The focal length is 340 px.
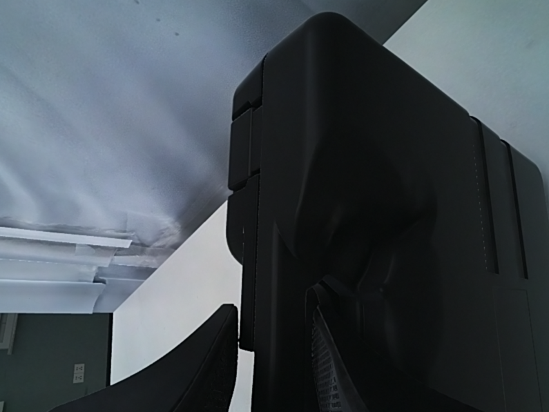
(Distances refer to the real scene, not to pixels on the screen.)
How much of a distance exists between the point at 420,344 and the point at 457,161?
3.22 inches

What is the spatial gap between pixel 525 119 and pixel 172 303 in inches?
25.88

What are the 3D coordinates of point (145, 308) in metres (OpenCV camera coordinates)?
(-0.325, 0.258, 0.837)

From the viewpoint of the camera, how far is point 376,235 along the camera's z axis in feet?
0.407

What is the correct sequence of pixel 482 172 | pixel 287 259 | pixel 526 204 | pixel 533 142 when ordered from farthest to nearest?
1. pixel 533 142
2. pixel 526 204
3. pixel 482 172
4. pixel 287 259

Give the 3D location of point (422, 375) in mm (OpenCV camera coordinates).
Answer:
(46, 53, 104)

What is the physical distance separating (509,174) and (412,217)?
0.106 meters

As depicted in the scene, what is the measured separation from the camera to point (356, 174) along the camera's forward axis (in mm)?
109

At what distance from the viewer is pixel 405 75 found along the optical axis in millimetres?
133

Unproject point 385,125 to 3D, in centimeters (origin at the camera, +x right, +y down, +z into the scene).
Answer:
(3.7, -2.7, 11.8)

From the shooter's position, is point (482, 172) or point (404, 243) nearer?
point (404, 243)

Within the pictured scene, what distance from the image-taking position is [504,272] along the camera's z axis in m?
0.159

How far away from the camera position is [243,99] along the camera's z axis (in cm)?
13.5

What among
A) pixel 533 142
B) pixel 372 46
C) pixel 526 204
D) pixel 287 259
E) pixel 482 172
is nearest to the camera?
pixel 287 259

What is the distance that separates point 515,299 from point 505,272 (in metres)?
0.015

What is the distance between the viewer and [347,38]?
4.46 inches

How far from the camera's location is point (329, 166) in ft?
0.337

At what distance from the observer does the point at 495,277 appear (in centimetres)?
15.1

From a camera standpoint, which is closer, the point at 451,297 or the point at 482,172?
the point at 451,297

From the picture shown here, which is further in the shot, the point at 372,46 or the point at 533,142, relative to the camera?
the point at 533,142

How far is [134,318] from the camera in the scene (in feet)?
2.928

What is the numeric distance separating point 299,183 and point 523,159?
7.12 inches

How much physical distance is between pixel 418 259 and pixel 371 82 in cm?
6.2
